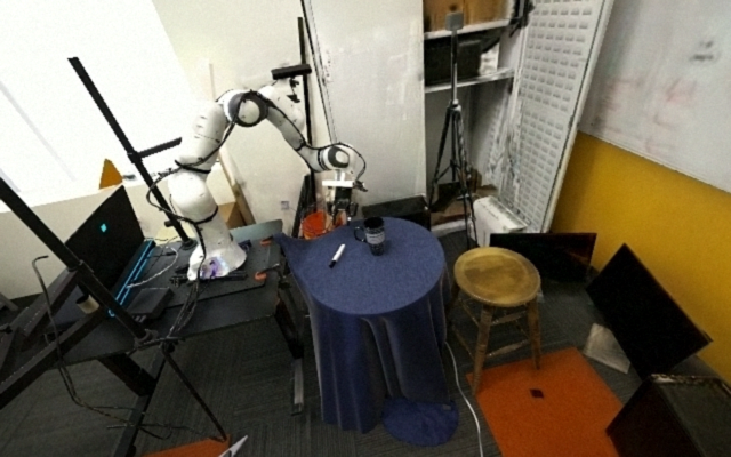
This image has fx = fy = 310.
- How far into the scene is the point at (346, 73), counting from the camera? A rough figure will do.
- ~6 ft.
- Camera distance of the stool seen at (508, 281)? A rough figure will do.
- ~4 ft.
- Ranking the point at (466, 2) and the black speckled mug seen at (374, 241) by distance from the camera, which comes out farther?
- The point at (466, 2).
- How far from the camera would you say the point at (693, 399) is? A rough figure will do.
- ~3 ft.
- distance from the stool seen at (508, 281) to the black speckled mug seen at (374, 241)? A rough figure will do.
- ~2 ft.
